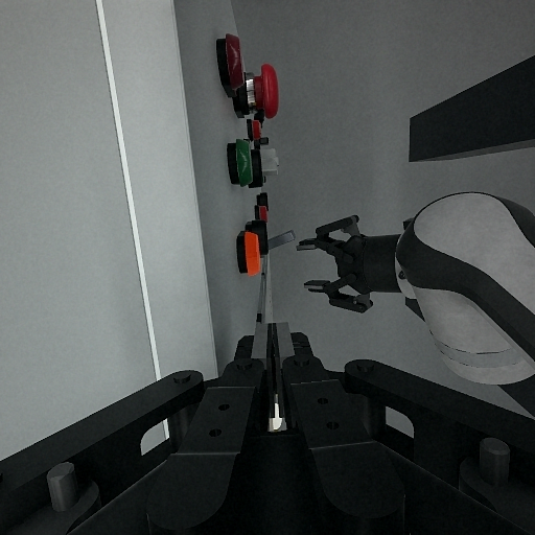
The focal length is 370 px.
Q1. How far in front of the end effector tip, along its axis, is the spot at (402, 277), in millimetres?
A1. Around 261 millimetres forward.

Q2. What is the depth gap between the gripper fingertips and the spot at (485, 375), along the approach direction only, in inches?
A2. 6.1 inches forward.

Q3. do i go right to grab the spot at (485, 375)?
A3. Yes

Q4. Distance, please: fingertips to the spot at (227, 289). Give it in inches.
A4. The fingertips are 1.6 inches from the spot at (227, 289).

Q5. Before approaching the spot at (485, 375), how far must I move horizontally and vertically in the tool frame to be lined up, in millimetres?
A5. Aligning the claw with the spot at (485, 375) in gripper coordinates takes 187 millimetres right and 91 millimetres down.

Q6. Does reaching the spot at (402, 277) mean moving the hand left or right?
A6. Right, no doubt.

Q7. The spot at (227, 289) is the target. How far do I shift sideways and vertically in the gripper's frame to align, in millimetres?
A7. To line the gripper up with the spot at (227, 289) in its own frame, it should move 22 millimetres left and 19 millimetres up.

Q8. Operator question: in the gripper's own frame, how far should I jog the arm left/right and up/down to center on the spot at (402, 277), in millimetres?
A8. In gripper coordinates, pointing the fingers straight at the spot at (402, 277) calls for a shift of 149 millimetres right and 27 millimetres down.

